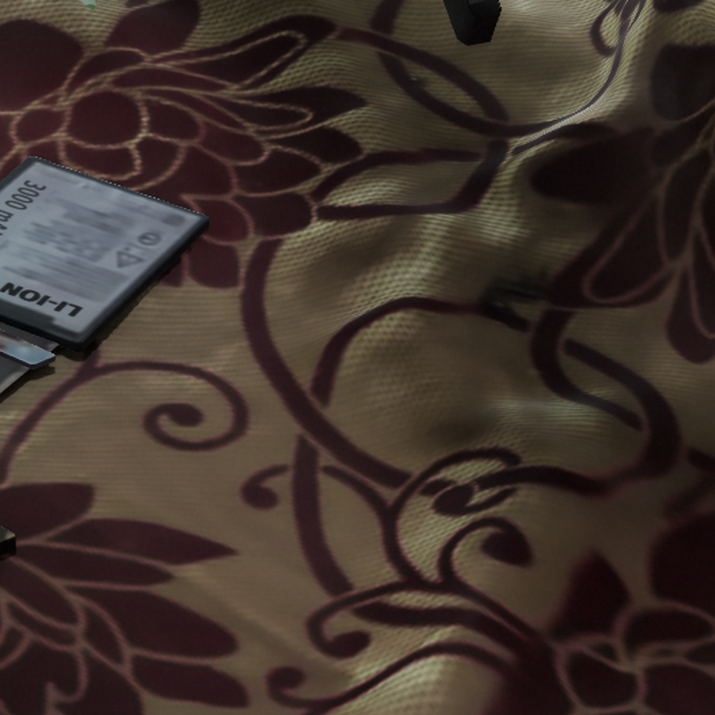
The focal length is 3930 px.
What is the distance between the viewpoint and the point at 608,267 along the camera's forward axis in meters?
1.164

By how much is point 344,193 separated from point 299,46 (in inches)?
3.33

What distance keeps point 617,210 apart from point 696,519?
149mm

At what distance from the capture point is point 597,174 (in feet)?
3.890

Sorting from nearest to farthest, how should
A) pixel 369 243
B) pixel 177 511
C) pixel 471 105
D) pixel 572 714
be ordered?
pixel 572 714 → pixel 177 511 → pixel 369 243 → pixel 471 105

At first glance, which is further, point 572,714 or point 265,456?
point 265,456

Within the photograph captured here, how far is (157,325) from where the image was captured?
44.62 inches

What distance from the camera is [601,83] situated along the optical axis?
123.3cm

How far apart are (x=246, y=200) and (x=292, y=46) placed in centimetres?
8.0

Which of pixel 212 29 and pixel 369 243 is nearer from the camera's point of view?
pixel 369 243

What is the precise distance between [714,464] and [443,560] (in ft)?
0.315

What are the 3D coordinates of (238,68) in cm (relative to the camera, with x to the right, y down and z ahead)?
(-3.8, -9.1, 124.3)

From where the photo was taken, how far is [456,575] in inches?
40.07

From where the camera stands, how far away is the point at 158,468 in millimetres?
1077

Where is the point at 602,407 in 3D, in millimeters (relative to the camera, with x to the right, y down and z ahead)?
(68, 14, 1092)

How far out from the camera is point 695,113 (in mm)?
1196

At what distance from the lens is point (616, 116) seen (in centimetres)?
119.9
